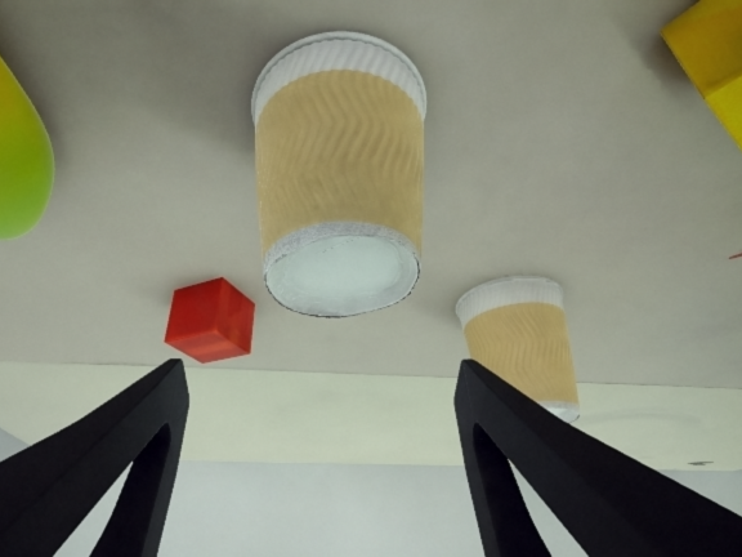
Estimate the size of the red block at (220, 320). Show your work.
Real size ≈ 5.5 cm
Edge pixels: (169, 316), (253, 324)
Apparent size = √((253 − 169)² + (324 − 316)²) = 84 px
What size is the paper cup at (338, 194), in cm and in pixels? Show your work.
Real size ≈ 10.3 cm
Edge pixels: (338, 30), (338, 318)
Apparent size = 318 − 30 = 288 px
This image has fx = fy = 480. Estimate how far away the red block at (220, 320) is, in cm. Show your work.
Distance from the camera = focal length × real size / apparent size = 480 × 5.5 / 84 = 31.4 cm
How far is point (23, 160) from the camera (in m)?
0.176
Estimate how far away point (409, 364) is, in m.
0.431
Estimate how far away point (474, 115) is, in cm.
20.1
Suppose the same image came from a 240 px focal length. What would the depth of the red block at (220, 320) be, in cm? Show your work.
Distance from the camera = focal length × real size / apparent size = 240 × 5.5 / 84 = 15.7 cm
